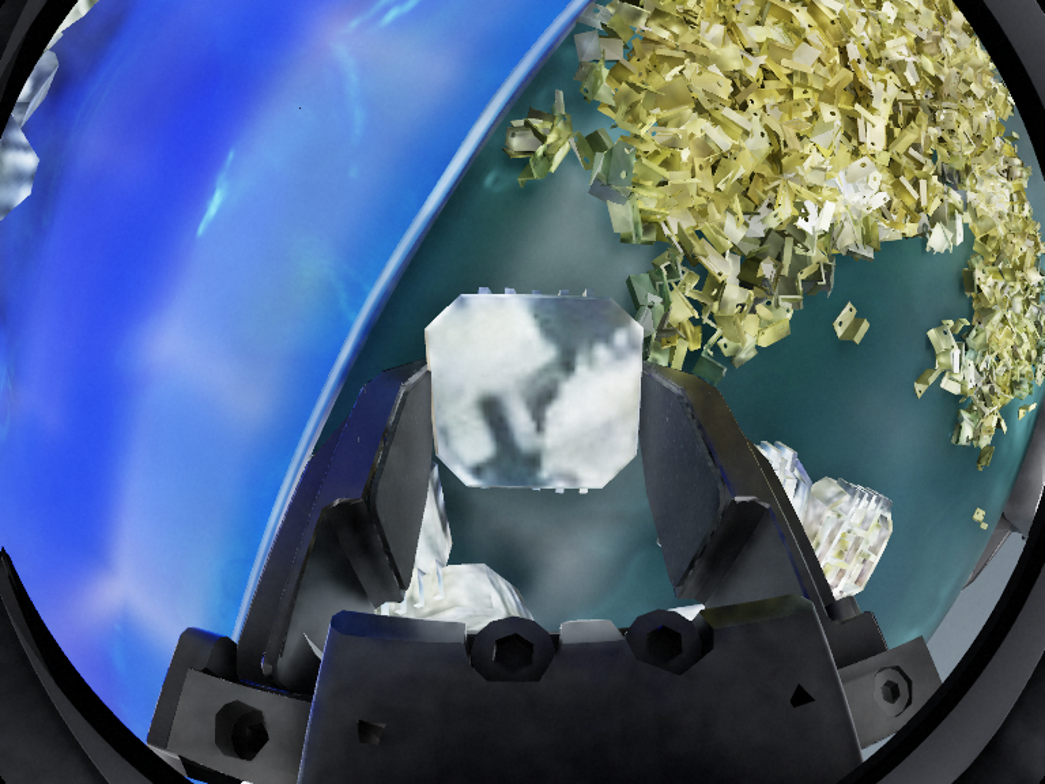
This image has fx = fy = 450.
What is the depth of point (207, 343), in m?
0.093
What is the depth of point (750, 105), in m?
0.106
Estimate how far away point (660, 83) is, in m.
0.106
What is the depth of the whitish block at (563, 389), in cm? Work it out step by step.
Physical span ≈ 4.5 cm
Edge pixels: (431, 388), (640, 391)
Apparent span = sqrt((640 - 431)^2 + (391 - 388)^2) = 209 px
Depth = focal length * physical span / apparent span = 450 * 4.5 / 209 = 9.7 cm
